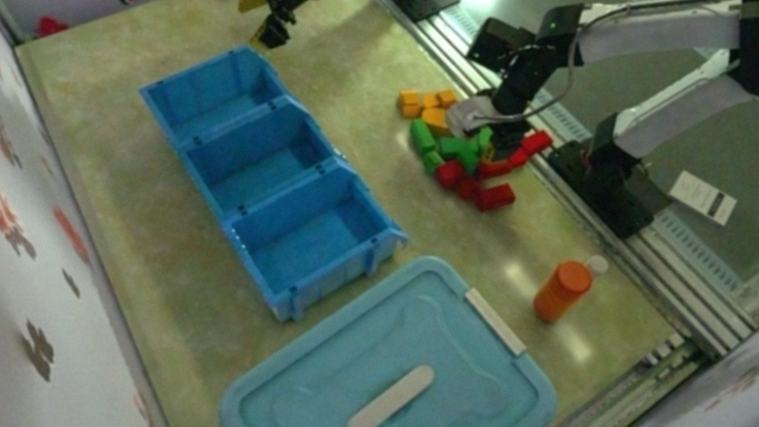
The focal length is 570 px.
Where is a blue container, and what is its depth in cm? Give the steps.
Location: (321, 215)
Endpoints: (286, 188), (345, 282)
Span in pixels = √((345 - 286)² + (282 - 188)²) = 111 px
Actual span ≈ 17.4 cm
Distance = focal length × actual span / span in pixels = 570 × 17.4 / 111 = 89.4 cm
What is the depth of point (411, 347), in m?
0.667
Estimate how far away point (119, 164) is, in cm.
100.4
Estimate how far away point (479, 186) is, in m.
0.985
